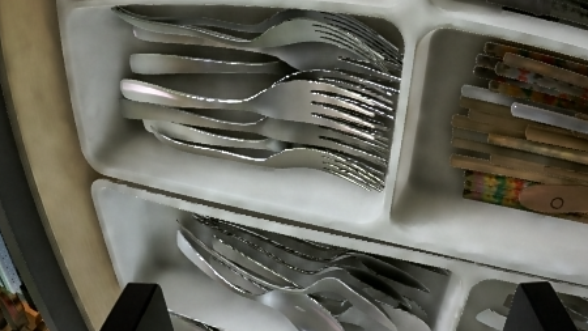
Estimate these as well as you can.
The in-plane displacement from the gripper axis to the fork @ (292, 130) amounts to 2.5cm left and 1.9cm down.
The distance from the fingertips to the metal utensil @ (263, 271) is 24.4cm.
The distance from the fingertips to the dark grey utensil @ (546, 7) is 17.6cm.
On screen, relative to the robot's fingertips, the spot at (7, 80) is higher.
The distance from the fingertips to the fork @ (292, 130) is 17.4cm.
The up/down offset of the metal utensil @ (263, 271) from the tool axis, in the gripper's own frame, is 14.1cm down.
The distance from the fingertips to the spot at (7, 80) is 24.6cm.
